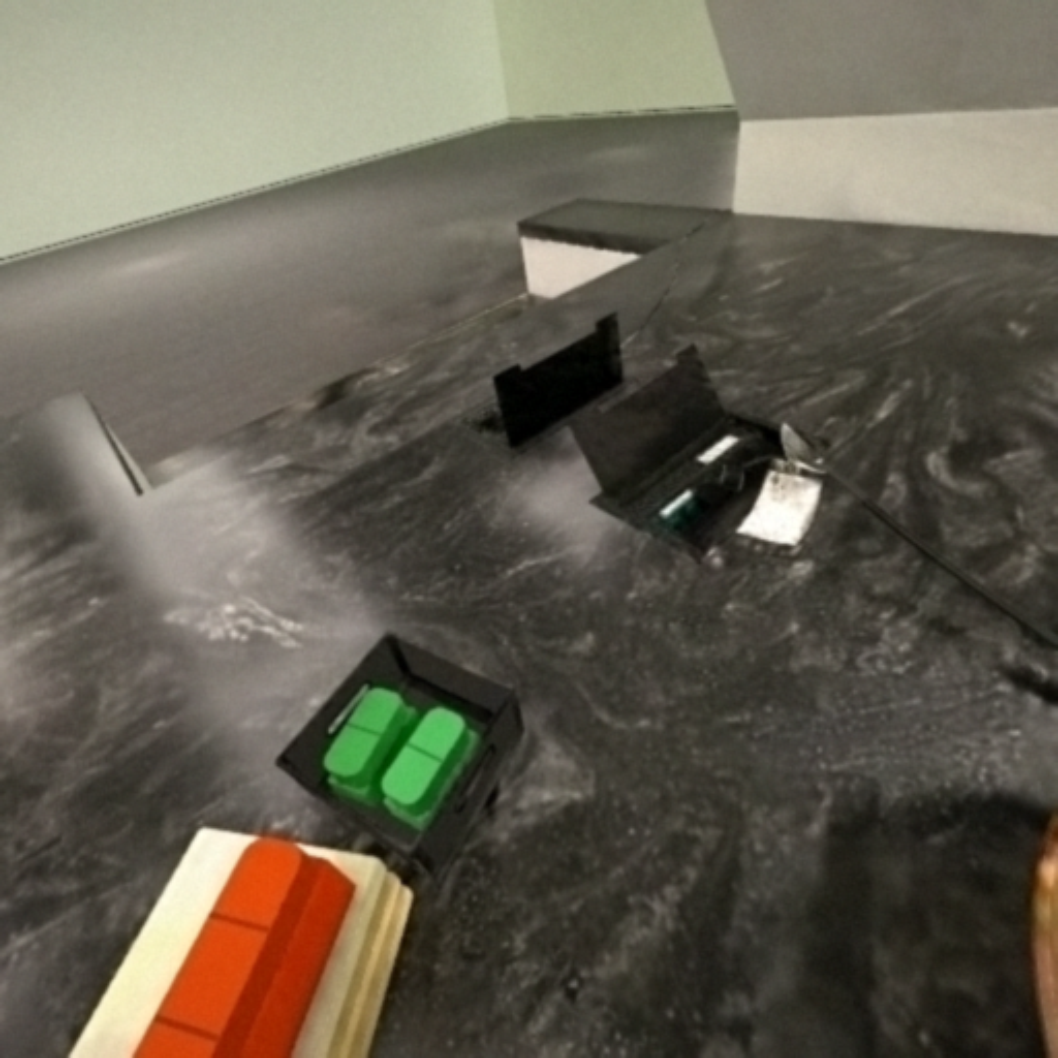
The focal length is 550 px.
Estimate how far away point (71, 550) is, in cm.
62.8
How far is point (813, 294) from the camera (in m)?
0.846
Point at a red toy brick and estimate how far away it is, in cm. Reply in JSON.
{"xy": [228, 1011], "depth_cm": 19.7}
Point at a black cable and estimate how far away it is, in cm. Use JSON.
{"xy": [784, 519], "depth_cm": 48.2}
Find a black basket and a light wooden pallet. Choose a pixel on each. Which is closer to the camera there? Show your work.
Black basket: pixel (414, 676), depth ≈ 42.5 cm
Light wooden pallet: pixel (335, 1011), depth ≈ 24.2 cm
Comparison: 24.2 < 42.5
Closer: light wooden pallet
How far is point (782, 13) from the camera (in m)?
0.875
